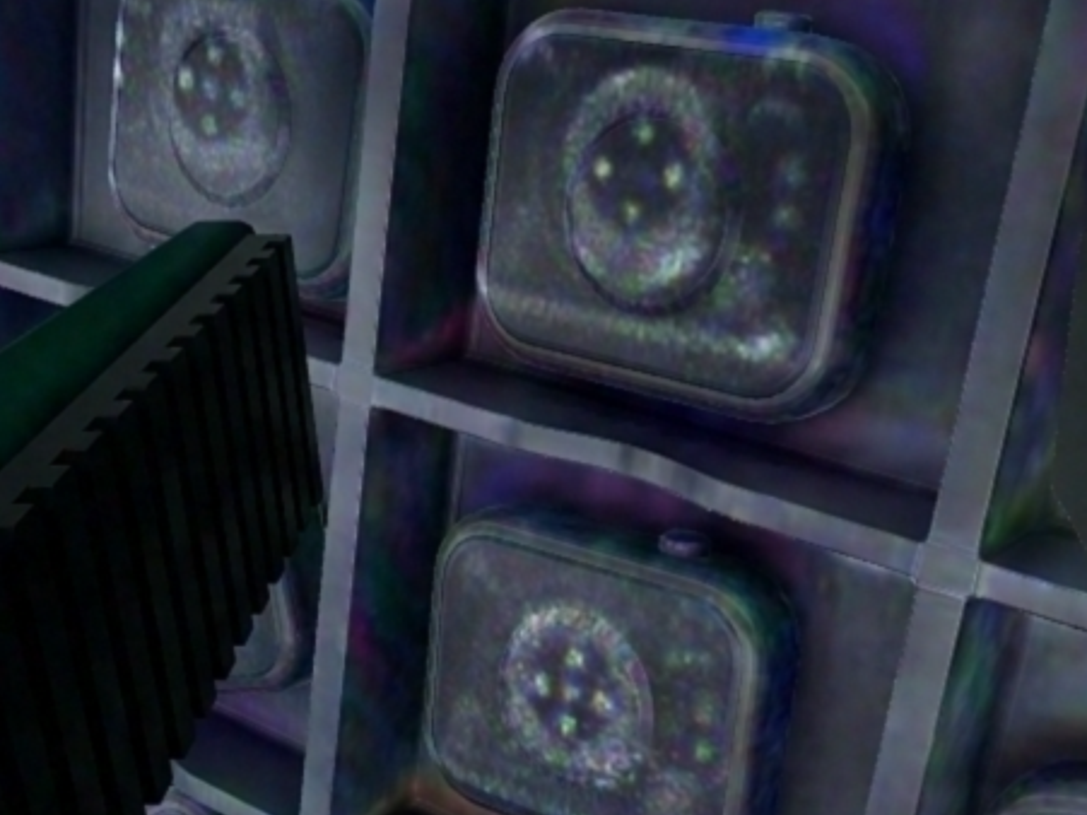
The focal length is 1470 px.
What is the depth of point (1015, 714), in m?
0.16
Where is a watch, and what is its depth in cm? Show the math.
Pixel: (745, 285)
Edge pixels: (651, 394), (720, 24)
Apparent span = sqrt((720 - 651)^2 + (394 - 24)^2) = 376 px
Physical span ≈ 3.8 cm
Distance from the camera = focal length * physical span / apparent span = 1470 * 3.8 / 376 = 14.9 cm
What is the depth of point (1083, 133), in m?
0.13
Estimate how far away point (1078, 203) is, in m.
0.13
